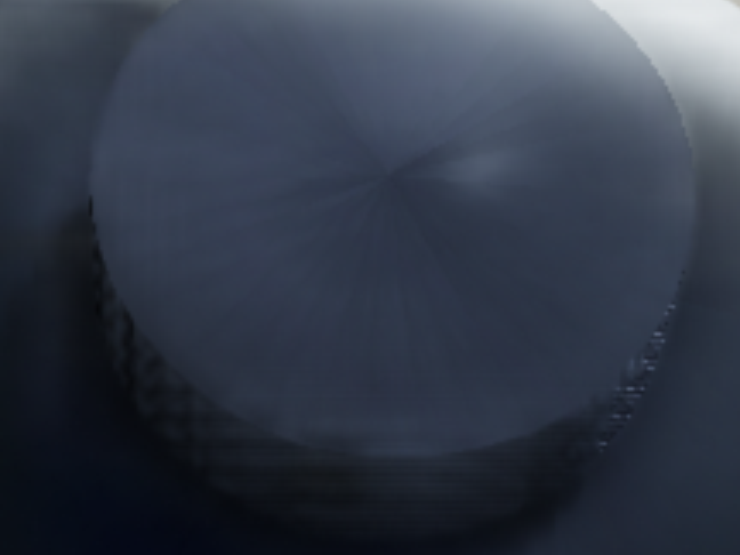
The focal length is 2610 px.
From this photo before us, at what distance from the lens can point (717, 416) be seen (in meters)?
0.117

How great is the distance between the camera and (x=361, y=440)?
0.105 metres

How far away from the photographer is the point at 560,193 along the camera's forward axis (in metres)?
0.113

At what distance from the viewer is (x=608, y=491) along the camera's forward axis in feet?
0.373

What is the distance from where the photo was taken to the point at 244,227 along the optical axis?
11.1cm

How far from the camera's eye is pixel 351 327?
0.355 ft

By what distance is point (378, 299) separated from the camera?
109 millimetres

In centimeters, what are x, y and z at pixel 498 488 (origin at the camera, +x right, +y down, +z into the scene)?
(0.5, 0.9, 10.9)

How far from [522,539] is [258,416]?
14 mm

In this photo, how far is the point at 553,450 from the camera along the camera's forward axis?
0.359 feet

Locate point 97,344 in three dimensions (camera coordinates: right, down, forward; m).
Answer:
(-0.012, 0.003, 0.116)

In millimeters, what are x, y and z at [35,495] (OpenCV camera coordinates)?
(-14, 9, 113)

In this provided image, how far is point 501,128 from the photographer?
0.377 feet

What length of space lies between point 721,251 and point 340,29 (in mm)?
21
